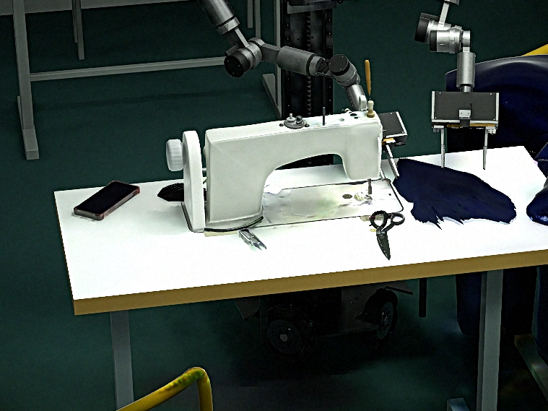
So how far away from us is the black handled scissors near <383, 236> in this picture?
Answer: Approx. 4.36 m
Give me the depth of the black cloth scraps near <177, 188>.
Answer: Approx. 4.58 m
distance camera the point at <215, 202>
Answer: Approx. 4.44 m
